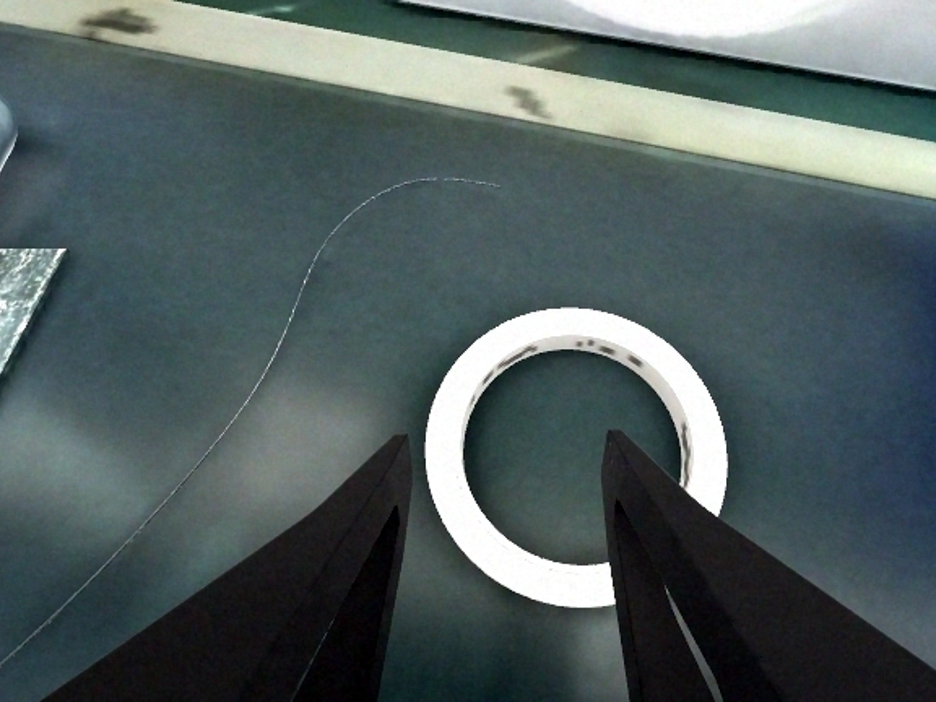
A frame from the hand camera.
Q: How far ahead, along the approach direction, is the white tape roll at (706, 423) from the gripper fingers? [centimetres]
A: 4.7 cm
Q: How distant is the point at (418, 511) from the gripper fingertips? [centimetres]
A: 7.0 cm
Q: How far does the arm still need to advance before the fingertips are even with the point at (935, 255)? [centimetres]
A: 12.1 cm
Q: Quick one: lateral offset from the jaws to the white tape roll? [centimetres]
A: right: 6.5 cm
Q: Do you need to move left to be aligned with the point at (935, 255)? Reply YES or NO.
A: NO
